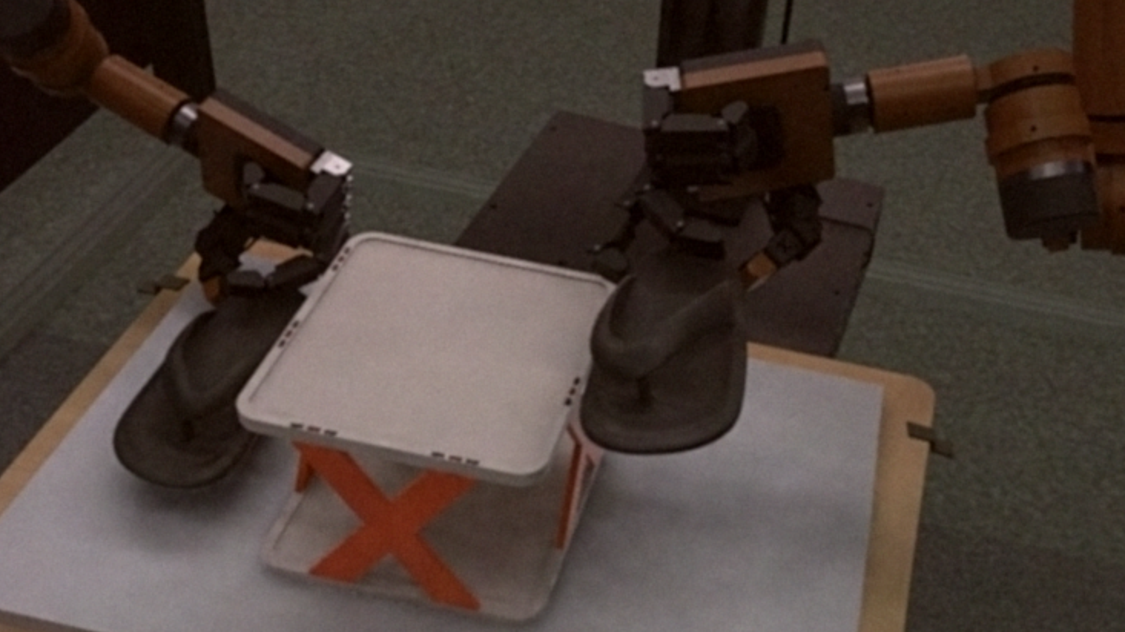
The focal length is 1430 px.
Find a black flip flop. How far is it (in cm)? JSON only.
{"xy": [697, 381], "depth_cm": 103.7}
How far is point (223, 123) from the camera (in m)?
1.313
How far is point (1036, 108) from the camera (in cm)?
113.6
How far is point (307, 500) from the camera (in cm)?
123.3
